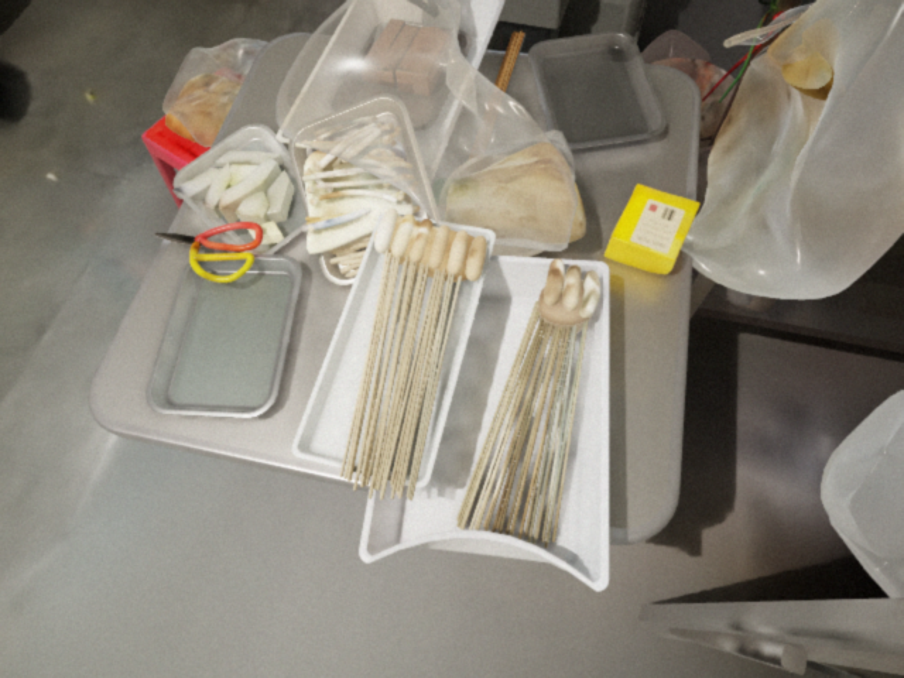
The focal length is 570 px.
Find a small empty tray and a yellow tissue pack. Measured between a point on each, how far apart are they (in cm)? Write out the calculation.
Small empty tray: pixel (592, 108), depth: about 94.1 cm
Yellow tissue pack: pixel (644, 230), depth: about 77.8 cm
Difference across the image: about 23.5 cm
Depth difference = 94.1 - 77.8 = 16.3 cm
Straight-line distance = sqrt(difference across the image^2 + depth difference^2) = sqrt(23.5^2 + 16.3^2) = 28.6 cm
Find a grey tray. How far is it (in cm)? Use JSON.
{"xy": [198, 377], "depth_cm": 78.1}
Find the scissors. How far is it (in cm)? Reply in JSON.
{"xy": [184, 239], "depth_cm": 85.0}
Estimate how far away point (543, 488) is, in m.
0.664
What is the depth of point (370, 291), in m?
0.737
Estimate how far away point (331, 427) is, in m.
0.663
